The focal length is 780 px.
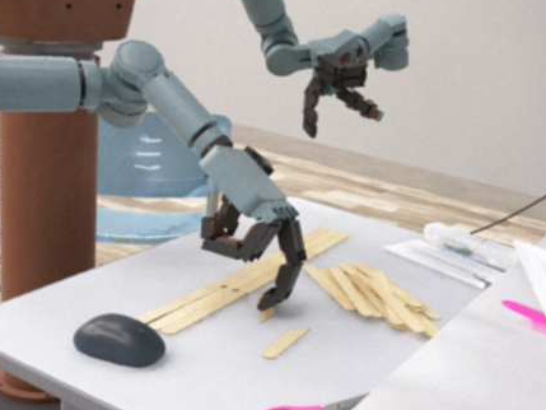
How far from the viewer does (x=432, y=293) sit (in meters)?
1.07

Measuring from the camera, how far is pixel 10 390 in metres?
1.36

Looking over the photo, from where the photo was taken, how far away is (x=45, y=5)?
1.12 meters

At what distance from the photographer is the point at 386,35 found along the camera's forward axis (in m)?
1.56

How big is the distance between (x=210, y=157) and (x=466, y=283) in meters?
0.44

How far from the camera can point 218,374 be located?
81.7 cm

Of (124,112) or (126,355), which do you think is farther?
(124,112)

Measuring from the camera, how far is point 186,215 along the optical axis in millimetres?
2166

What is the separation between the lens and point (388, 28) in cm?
156.8

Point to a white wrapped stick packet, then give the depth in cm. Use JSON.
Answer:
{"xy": [493, 250], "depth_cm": 115.0}

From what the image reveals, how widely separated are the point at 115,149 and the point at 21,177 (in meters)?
0.53

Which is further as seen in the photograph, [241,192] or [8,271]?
[8,271]

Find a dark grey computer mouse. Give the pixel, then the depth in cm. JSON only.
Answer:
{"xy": [131, 344], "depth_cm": 81.3}

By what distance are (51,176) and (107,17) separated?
0.26 m

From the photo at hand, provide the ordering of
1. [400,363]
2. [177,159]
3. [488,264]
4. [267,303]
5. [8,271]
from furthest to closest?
[177,159] → [8,271] → [488,264] → [267,303] → [400,363]

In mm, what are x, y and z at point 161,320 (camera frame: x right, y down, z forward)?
(-130, 134, 917)

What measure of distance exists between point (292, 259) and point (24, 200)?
0.53 meters

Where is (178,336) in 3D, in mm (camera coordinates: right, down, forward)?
(-106, 149, 889)

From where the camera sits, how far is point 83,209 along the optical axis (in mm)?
1301
